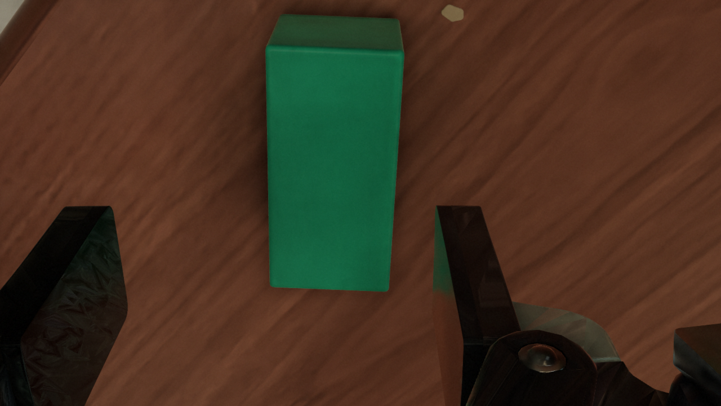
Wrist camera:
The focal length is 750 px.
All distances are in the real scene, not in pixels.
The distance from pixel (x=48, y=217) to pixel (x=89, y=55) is 5 cm.
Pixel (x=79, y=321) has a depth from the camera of 11 cm.
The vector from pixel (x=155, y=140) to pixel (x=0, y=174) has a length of 4 cm.
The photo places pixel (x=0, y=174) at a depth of 20 cm.
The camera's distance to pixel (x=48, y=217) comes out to 21 cm.
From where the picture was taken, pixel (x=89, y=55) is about 19 cm away.
